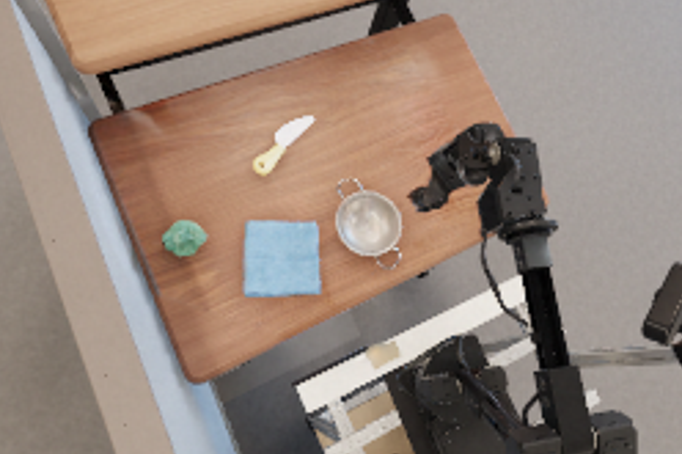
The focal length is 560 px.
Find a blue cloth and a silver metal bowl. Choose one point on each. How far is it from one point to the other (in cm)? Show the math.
Blue cloth: at (284, 257), depth ≈ 79.7 cm
Silver metal bowl: at (372, 221), depth ≈ 85.3 cm
Offset across the image ≈ 13.1 cm
Depth offset = 85.3 - 79.7 = 5.6 cm
Total distance = √(offset across the image² + depth offset²) = √(13.1² + 5.6²) = 14.2 cm
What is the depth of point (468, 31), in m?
1.739
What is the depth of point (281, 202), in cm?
82.5
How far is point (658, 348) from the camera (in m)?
0.632
